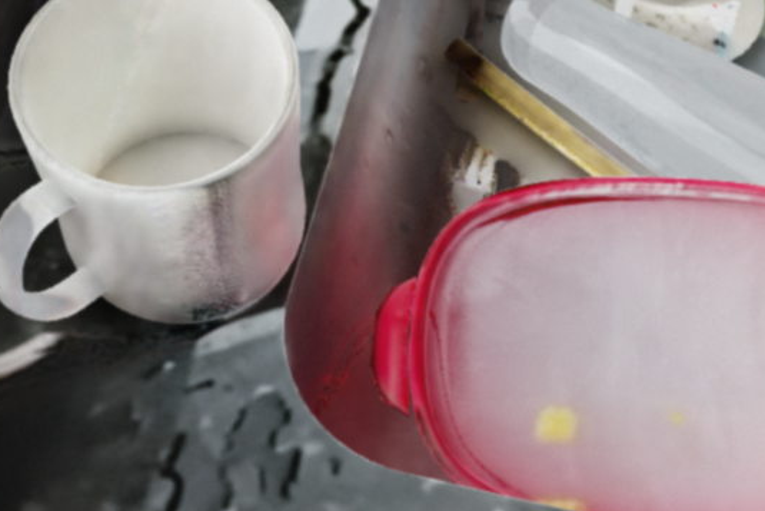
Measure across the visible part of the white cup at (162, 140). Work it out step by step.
True size ≈ 8.4 cm
Endpoints: (23, 137), (300, 143)
Size in the image = √((300 − 23)² + (143 − 137)²) = 277 px
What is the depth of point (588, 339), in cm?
52.8
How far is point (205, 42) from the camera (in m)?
0.463
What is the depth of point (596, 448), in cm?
51.0
